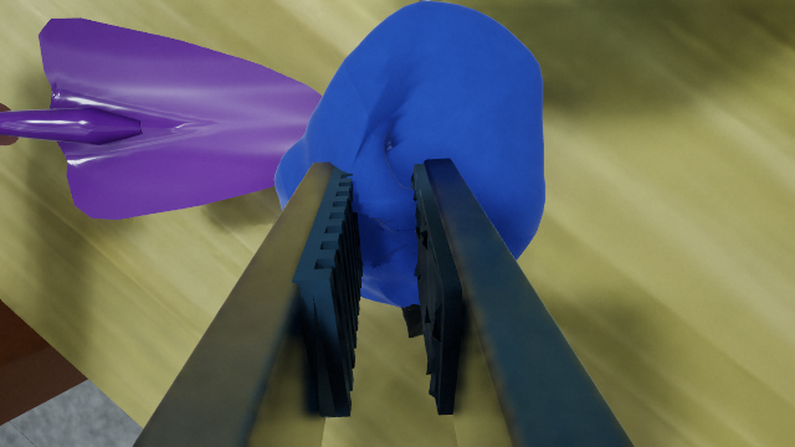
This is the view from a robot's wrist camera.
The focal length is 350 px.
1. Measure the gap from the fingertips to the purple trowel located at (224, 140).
Right now, the purple trowel located at (224, 140) is 9.1 centimetres from the gripper tips.
